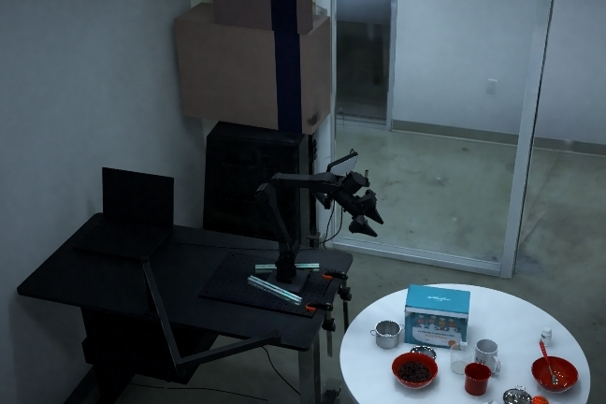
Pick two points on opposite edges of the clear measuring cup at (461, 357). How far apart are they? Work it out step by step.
True size ≈ 13.5 cm
Edge pixels: (461, 338), (461, 375)
Size in the image = 375 − 338 = 37 px
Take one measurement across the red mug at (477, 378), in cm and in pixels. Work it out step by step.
True size ≈ 11.5 cm
Edge pixels: (476, 396), (478, 362)
Size in the image = √((478 − 476)² + (396 − 362)²) = 34 px
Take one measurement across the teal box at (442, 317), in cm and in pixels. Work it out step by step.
True size ≈ 23.2 cm
Edge pixels: (405, 313), (468, 321)
Size in the image = √((468 − 405)² + (321 − 313)²) = 64 px
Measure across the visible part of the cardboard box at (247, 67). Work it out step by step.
True size ≈ 78.9 cm
Edge pixels: (178, 60), (329, 76)
Size in the image = √((329 − 178)² + (76 − 60)²) = 152 px
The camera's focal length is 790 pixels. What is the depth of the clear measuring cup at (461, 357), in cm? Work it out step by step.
Depth = focal length × true size ÷ size in the image = 790 × 13.5 ÷ 37 = 288.2 cm
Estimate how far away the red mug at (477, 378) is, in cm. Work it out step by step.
Depth = focal length × true size ÷ size in the image = 790 × 11.5 ÷ 34 = 267.2 cm
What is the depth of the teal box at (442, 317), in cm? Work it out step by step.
Depth = focal length × true size ÷ size in the image = 790 × 23.2 ÷ 64 = 286.4 cm
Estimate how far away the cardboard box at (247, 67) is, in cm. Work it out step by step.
Depth = focal length × true size ÷ size in the image = 790 × 78.9 ÷ 152 = 410.1 cm
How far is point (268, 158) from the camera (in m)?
4.075
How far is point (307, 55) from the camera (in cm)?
384.6
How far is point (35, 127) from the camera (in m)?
3.093
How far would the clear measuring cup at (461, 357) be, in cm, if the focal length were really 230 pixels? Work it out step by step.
Depth = focal length × true size ÷ size in the image = 230 × 13.5 ÷ 37 = 83.9 cm
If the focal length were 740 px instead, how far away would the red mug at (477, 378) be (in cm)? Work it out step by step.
Depth = focal length × true size ÷ size in the image = 740 × 11.5 ÷ 34 = 250.3 cm
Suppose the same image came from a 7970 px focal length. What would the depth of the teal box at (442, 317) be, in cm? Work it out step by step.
Depth = focal length × true size ÷ size in the image = 7970 × 23.2 ÷ 64 = 2889.1 cm
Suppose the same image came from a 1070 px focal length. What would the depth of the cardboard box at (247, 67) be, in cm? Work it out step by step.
Depth = focal length × true size ÷ size in the image = 1070 × 78.9 ÷ 152 = 555.4 cm
